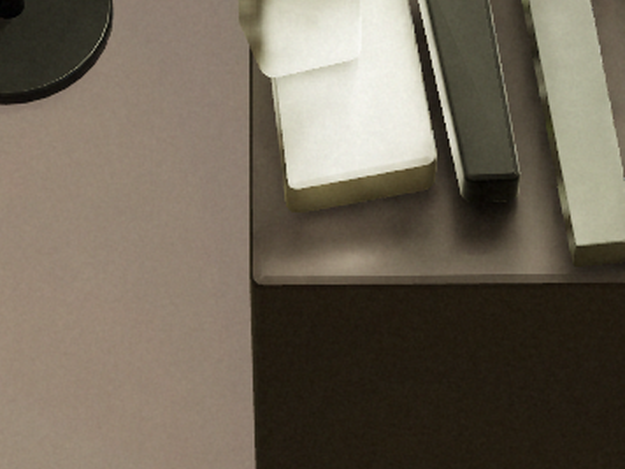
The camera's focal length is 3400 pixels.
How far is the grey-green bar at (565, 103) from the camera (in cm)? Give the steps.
Actual span ≈ 3.0 cm
Edge pixels: (542, 108), (608, 95)
Span in the image = √((608 - 542)² + (108 - 95)²) = 67 px
Depth = focal length · actual span / span in the image = 3400 · 3.0 / 67 = 152.2 cm
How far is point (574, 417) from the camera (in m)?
1.64
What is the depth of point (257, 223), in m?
1.55
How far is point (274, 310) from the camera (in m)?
1.56
